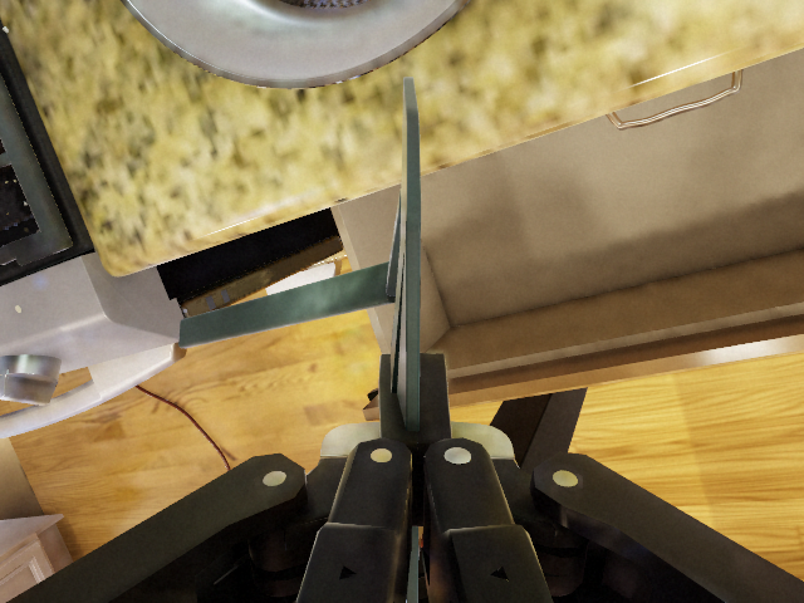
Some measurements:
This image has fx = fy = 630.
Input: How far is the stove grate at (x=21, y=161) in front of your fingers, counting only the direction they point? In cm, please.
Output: 29.4 cm
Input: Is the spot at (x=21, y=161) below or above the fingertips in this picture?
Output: Above
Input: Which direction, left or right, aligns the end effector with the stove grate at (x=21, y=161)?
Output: Left
